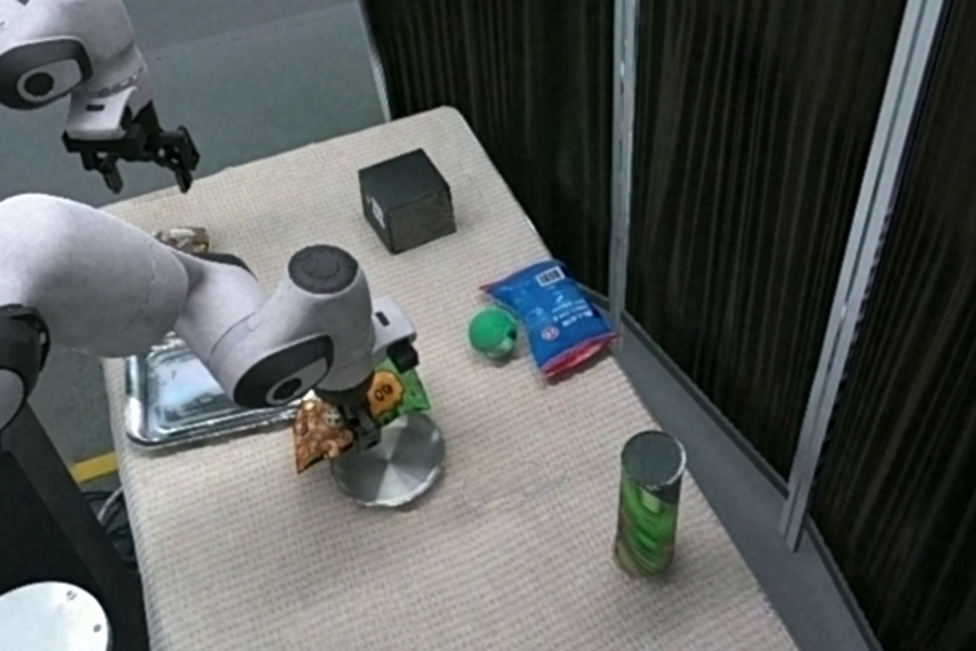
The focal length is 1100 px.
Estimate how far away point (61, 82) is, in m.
1.271
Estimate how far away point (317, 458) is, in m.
1.328
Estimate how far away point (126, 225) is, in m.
0.888
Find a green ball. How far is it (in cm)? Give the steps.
Location: (499, 323)
Endpoints: (467, 332), (517, 332)
Apparent size = 517 - 467 = 50 px
True size ≈ 6.7 cm
Depth = focal length × true size / apparent size = 1100 × 6.7 / 50 = 147.4 cm
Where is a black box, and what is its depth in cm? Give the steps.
Location: (397, 209)
Endpoints: (391, 157), (422, 244)
Apparent size = √((422 - 391)² + (244 - 157)²) = 92 px
True size ≈ 13.8 cm
Depth = focal length × true size / apparent size = 1100 × 13.8 / 92 = 165.0 cm
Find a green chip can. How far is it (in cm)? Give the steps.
Location: (634, 537)
Endpoints: (617, 522), (676, 529)
Apparent size = √((676 - 617)² + (529 - 522)²) = 59 px
True size ≈ 6.6 cm
Depth = focal length × true size / apparent size = 1100 × 6.6 / 59 = 123.1 cm
